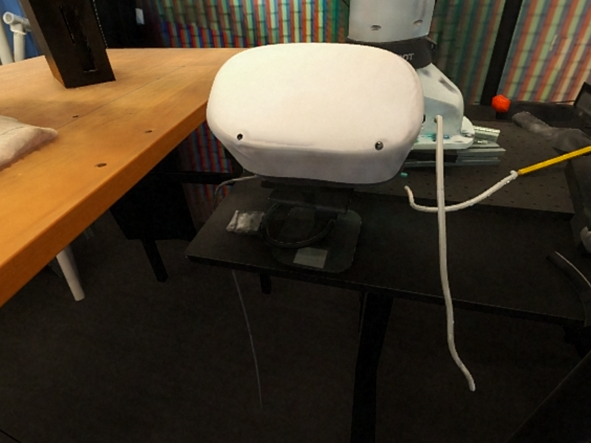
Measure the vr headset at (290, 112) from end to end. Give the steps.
Real size ≈ 15.6 cm
Opposite edges: (206, 109), (423, 119)
Apparent size = √((423 − 206)² + (119 − 109)²) = 217 px
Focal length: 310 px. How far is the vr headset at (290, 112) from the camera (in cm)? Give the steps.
Depth = focal length × real size ÷ apparent size = 310 × 15.6 ÷ 217 = 22.3 cm
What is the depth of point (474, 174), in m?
0.465
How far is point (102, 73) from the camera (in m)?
0.541
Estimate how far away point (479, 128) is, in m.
0.542
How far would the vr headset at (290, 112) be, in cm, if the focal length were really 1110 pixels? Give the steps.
Depth = focal length × real size ÷ apparent size = 1110 × 15.6 ÷ 217 = 79.8 cm
